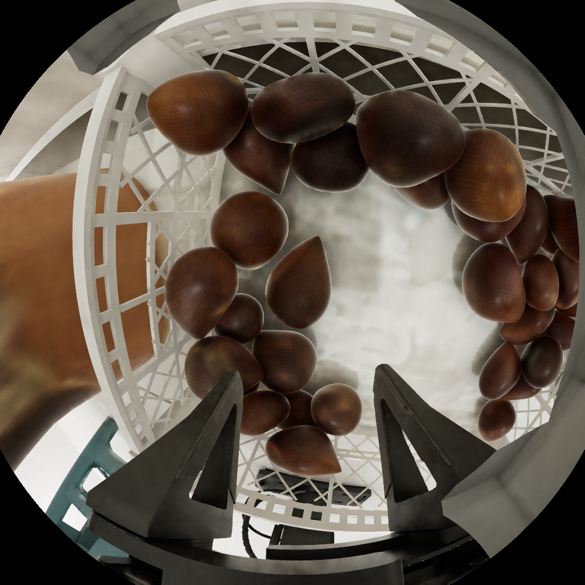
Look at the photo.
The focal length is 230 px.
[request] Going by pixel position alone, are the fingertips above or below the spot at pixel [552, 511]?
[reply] The fingertips appear above the spot at pixel [552, 511] in the shot.
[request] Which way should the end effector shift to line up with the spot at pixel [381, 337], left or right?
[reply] That's right.
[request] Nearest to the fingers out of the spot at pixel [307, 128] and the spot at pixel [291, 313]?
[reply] That would be the spot at pixel [291, 313].
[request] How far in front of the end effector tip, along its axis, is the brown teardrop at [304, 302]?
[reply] 2 in more.
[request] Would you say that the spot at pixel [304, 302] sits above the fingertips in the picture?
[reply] Yes.
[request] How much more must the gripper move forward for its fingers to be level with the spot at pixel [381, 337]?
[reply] About 3 in, forward only.
